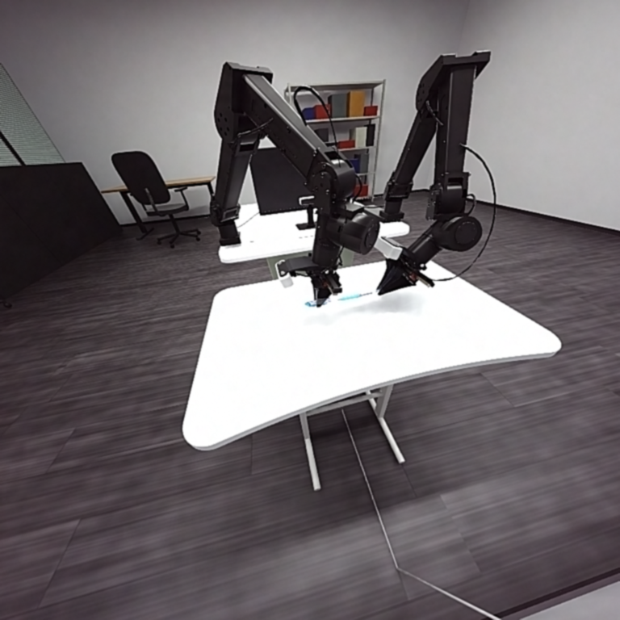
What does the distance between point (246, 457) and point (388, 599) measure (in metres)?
0.596

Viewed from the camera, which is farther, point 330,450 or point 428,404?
point 428,404

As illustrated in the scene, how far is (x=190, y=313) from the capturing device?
1.703m

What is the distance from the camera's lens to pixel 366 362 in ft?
1.319

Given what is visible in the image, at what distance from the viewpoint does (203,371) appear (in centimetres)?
41.1

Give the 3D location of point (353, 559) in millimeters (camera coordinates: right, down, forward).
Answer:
(135, 764, 635)

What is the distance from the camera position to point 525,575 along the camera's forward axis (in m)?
0.590

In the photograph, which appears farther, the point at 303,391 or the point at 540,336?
the point at 540,336

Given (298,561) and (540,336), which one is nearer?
(540,336)

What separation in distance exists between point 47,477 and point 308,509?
1.098 m

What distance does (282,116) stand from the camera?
0.327 m

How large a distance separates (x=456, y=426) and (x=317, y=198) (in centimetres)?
109.0

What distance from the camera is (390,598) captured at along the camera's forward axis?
57.5 cm

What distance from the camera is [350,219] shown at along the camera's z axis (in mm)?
341

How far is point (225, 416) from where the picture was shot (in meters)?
0.338

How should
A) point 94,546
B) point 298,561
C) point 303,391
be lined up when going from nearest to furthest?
1. point 303,391
2. point 298,561
3. point 94,546

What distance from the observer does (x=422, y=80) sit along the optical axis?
0.454m

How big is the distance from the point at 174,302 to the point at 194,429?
1866 millimetres

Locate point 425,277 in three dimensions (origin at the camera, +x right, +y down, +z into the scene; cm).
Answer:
(24.7, -7.0, 44.1)

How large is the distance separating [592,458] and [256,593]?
126.5 centimetres

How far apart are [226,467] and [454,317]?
3.254ft

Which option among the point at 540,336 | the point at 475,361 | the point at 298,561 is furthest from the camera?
the point at 298,561

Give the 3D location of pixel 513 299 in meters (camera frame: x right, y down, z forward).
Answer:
(1.525, -0.076, 1.554)
